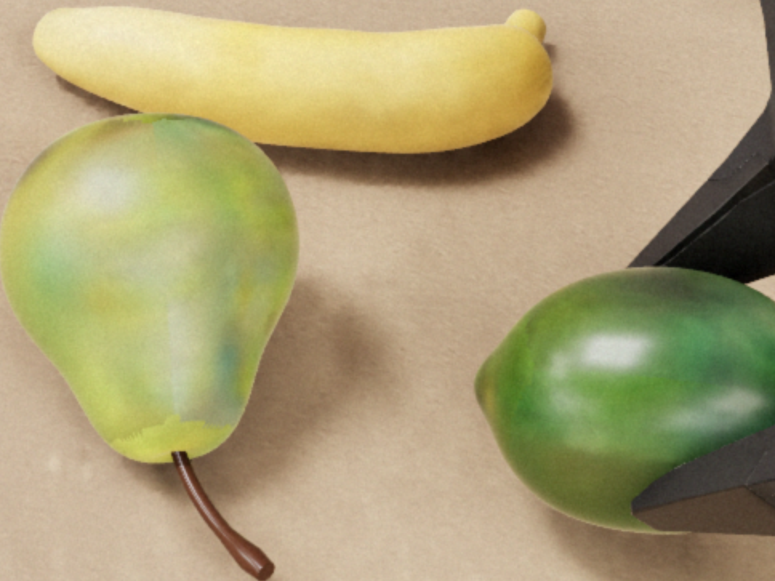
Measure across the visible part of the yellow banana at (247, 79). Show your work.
True span ≈ 14.2 cm
Edges: (65, 78), (552, 82)
Apparent span = √((552 − 65)² + (82 − 78)²) = 487 px
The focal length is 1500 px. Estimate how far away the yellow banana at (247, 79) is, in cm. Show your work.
Distance = focal length × true span ÷ apparent span = 1500 × 14.2 ÷ 487 = 43.7 cm
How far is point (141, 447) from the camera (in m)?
0.334
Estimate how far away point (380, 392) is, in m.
0.381
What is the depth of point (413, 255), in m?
0.420
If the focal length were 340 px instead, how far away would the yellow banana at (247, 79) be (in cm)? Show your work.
Distance = focal length × true span ÷ apparent span = 340 × 14.2 ÷ 487 = 9.9 cm
